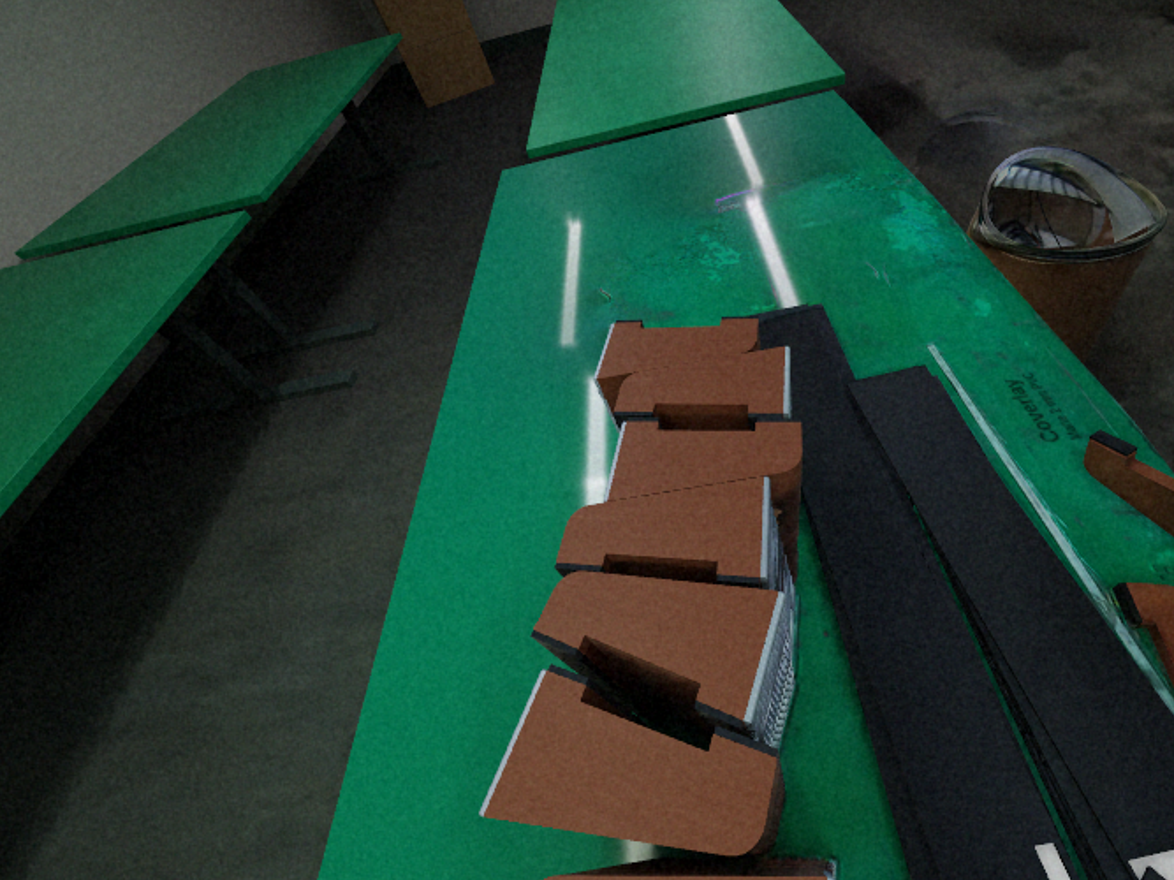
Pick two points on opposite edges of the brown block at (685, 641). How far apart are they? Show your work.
Real span ≈ 15.6 cm
Opposite edges: (546, 604), (768, 663)
Apparent span = √((768 - 546)² + (663 - 604)²) = 230 px
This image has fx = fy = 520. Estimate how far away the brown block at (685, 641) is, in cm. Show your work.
Distance from the camera = focal length · real span / apparent span = 520 · 15.6 / 230 = 35.3 cm
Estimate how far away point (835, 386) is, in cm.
70.8
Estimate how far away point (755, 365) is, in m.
0.48
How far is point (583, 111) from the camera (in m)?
1.58
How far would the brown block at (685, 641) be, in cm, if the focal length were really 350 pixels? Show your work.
Distance from the camera = focal length · real span / apparent span = 350 · 15.6 / 230 = 23.7 cm
